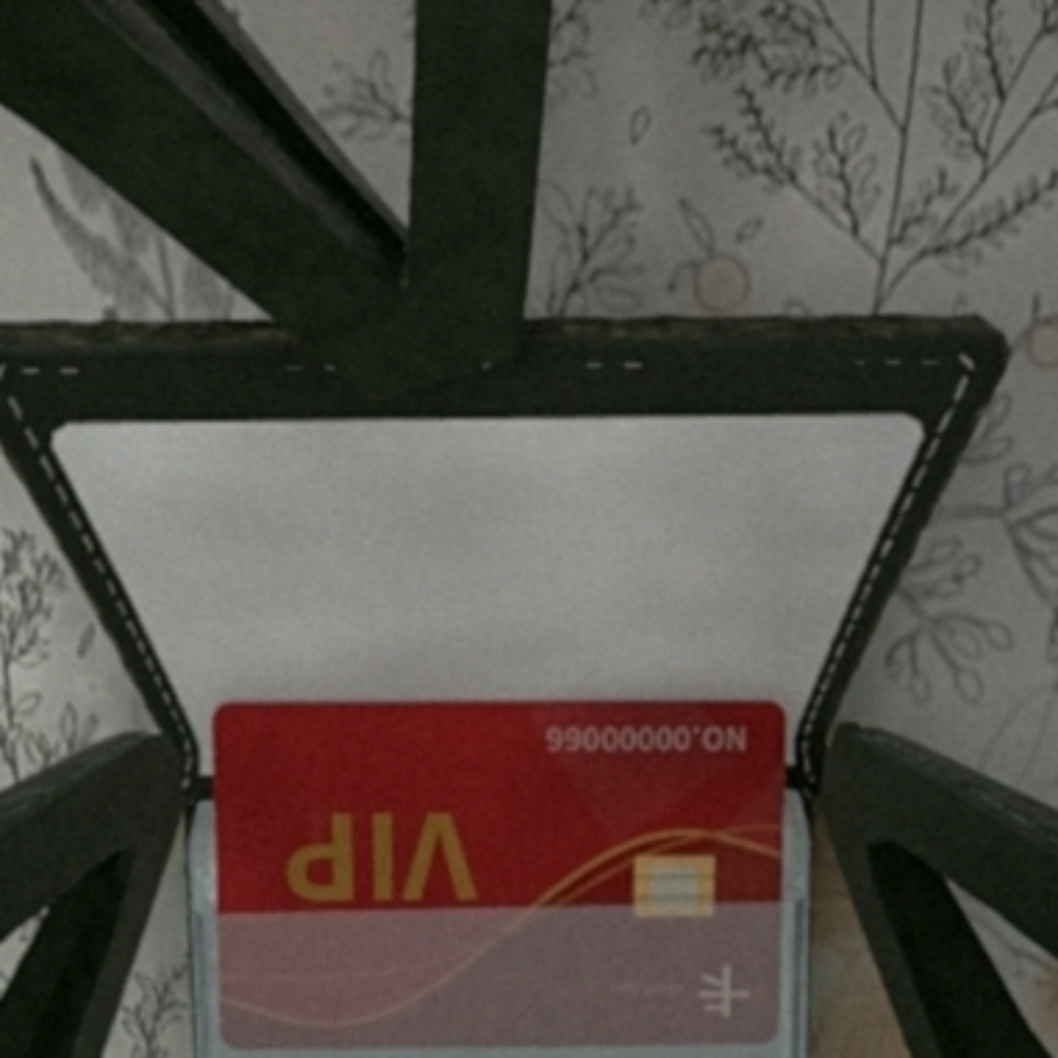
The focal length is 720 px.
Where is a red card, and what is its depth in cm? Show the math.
Position in the image: (484, 765)
Edges: (213, 806), (785, 806)
Size in pixels = 785 − 213 = 572 px
True size ≈ 8.6 cm
Depth = focal length × true size / size in pixels = 720 × 8.6 / 572 = 10.8 cm
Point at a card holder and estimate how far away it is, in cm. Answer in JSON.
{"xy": [603, 1039], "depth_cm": 11.0}
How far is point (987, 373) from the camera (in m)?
0.073
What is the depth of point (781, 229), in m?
0.116
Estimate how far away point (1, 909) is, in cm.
6.5
